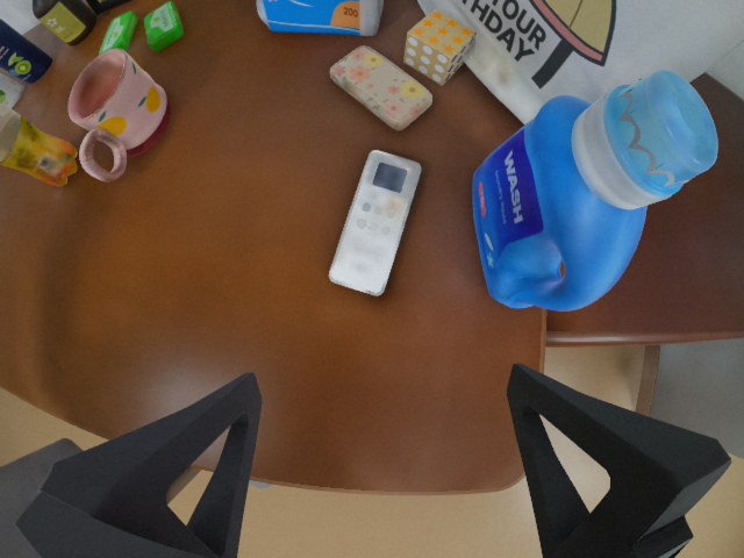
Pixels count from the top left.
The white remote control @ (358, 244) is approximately 5.4 cm in width.
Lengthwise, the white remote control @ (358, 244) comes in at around 13.5 cm.
